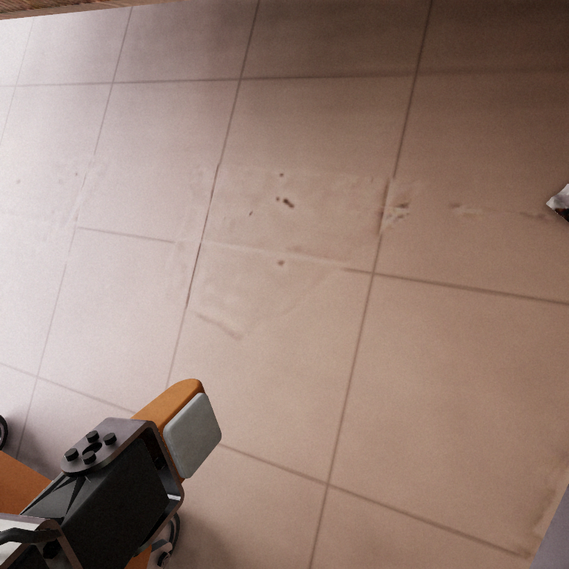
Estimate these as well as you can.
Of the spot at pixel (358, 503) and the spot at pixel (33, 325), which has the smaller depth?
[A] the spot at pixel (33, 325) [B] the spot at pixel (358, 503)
[B] the spot at pixel (358, 503)

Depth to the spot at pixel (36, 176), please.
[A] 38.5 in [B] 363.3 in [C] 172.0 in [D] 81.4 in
[A] 38.5 in

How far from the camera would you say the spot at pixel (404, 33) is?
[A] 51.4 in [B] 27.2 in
[B] 27.2 in

